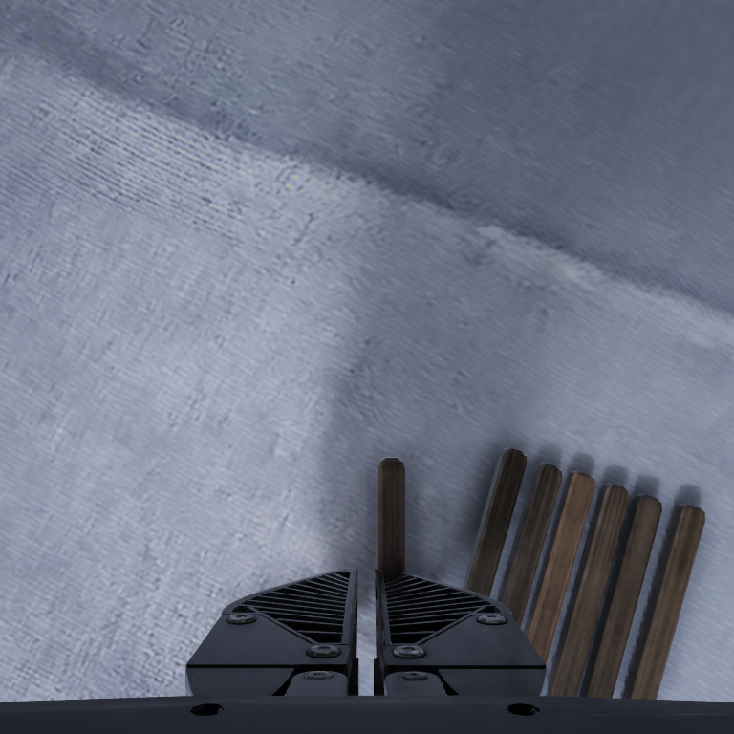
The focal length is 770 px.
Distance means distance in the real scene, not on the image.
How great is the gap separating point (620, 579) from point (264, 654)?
0.351 ft

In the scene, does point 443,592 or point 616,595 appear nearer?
point 443,592

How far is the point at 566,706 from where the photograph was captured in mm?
60

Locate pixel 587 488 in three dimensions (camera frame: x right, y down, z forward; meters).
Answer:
(0.055, 0.030, 0.192)

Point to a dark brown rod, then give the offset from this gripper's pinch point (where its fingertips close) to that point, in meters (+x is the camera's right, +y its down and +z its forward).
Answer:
(393, 531), offset (0.000, -0.022, -0.003)

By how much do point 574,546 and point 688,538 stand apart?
0.028 metres

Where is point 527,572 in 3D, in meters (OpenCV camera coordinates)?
(0.039, 0.051, 0.190)

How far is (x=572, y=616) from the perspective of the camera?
0.624 feet

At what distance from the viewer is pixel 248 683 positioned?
10.6 centimetres

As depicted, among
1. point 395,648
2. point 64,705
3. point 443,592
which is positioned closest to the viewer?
point 64,705

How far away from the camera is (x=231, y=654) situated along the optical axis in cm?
11.8

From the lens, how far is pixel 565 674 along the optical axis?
0.189 meters

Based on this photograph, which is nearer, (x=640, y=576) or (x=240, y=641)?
(x=240, y=641)

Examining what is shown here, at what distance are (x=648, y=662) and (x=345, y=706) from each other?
0.504ft

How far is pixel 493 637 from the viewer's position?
0.414 ft

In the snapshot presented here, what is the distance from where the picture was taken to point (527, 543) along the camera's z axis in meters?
0.190

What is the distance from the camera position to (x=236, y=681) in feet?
0.350

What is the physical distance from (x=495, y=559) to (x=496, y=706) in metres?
0.134
